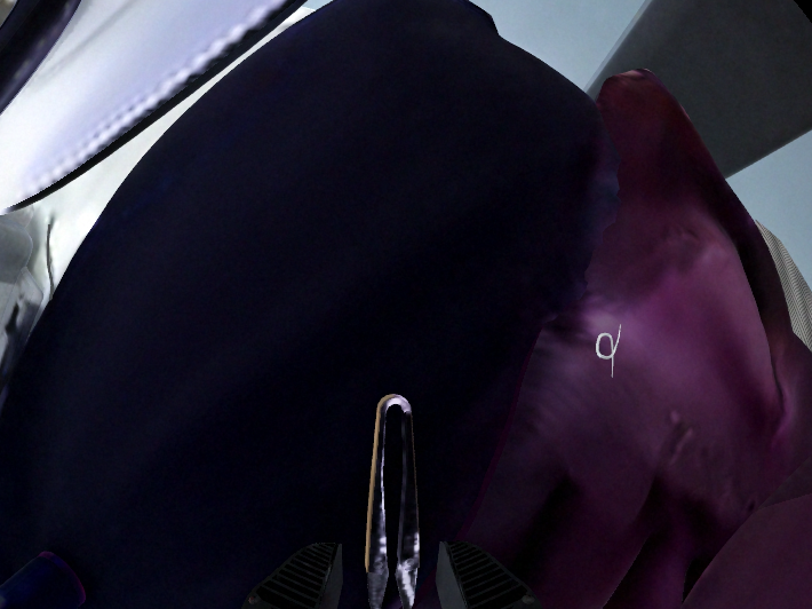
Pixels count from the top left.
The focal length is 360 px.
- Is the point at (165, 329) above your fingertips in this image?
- yes
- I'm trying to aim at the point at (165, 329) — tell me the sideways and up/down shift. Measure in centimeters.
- left: 9.1 centimeters; up: 9.2 centimeters
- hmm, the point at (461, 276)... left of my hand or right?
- right
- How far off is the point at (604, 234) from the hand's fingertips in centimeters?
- 16.3 centimeters
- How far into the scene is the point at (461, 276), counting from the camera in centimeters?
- 13.3 centimeters
